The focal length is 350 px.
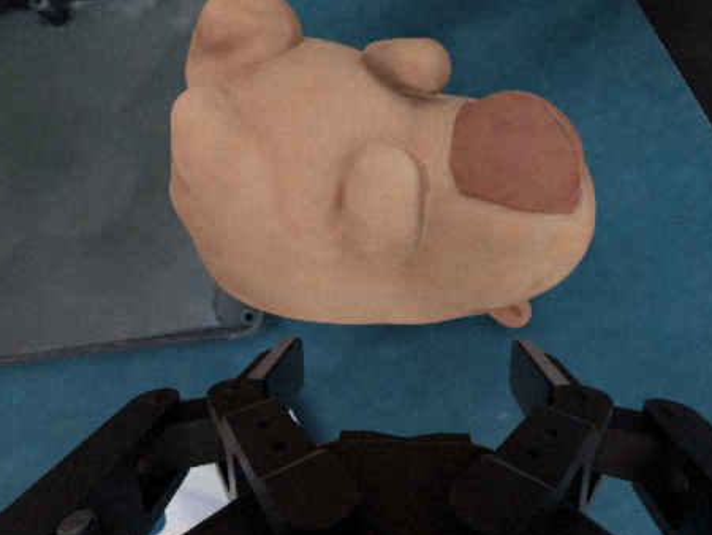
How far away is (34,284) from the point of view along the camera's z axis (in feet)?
0.946

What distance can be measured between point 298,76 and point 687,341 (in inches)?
11.22

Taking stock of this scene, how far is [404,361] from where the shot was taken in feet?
0.796

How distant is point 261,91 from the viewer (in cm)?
14.4

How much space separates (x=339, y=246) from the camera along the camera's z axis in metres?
0.139

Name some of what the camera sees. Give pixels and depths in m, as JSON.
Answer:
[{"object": "brown plush toy", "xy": [488, 190], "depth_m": 0.131}]

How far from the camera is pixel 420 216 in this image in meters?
0.131

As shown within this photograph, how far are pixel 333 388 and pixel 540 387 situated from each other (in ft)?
0.553

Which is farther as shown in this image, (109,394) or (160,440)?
(109,394)

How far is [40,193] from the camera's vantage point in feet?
0.967

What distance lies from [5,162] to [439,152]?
339mm

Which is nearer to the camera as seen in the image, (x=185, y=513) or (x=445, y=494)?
(x=445, y=494)

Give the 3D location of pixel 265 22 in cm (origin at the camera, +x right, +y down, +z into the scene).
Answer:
(-3.3, -9.3, 14.3)

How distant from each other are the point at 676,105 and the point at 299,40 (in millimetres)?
262

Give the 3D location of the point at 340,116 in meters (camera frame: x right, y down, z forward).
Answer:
(-0.004, -0.058, 0.138)

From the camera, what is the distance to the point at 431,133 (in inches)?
5.55

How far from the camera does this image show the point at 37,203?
29.4cm
